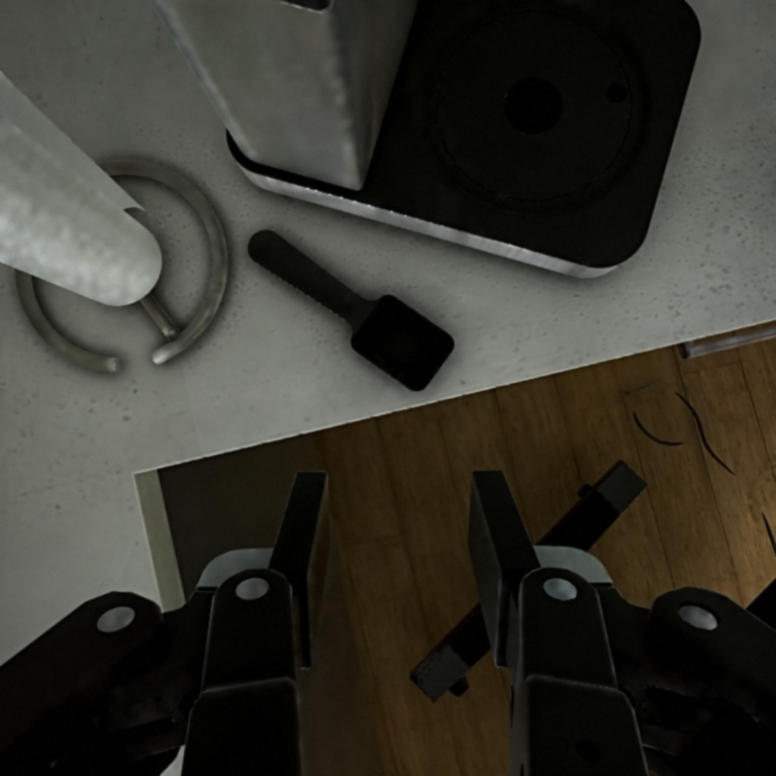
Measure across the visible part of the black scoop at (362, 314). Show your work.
Physical size ≈ 15.2 cm
Edges: (250, 237), (439, 368)
Apparent size = √((439 − 250)² + (368 − 237)²) = 230 px
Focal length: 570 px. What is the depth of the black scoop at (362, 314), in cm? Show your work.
Depth = focal length × physical size ÷ apparent size = 570 × 15.2 ÷ 230 = 37.7 cm
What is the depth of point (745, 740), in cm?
8.1
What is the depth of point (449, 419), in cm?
128.0
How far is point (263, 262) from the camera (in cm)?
37.0
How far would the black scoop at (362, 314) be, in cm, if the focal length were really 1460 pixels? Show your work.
Depth = focal length × physical size ÷ apparent size = 1460 × 15.2 ÷ 230 = 96.5 cm
